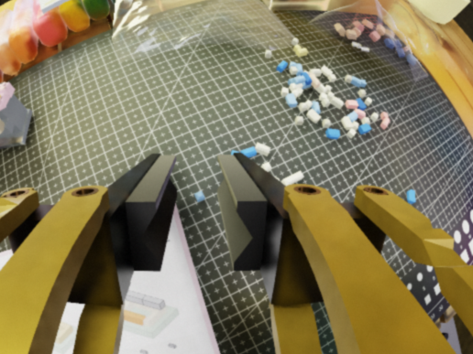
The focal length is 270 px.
Q1. You're looking through the wrist camera. How would you move to aim straight at the empty clear bag located at (135, 33)?
[1] left: 0.043 m, then down: 0.088 m
[2] left: 0.043 m, then up: 0.088 m
[3] right: 0.043 m, then up: 0.088 m
[4] right: 0.043 m, then down: 0.088 m
A1. 2

Q2. If I wanted my jaws lined up with the point at (91, 51), how far would I slide sideways?
[1] left: 0.080 m
[2] right: 0.080 m
A2. 1

Q3. how much to nudge the hand left or right for the point at (431, 119)
[1] left: 0.191 m
[2] right: 0.191 m
A3. 2

Q4. Does the ray from the fingers go within 0.05 m of the point at (312, 80)?
[1] Yes
[2] No
A4. 2

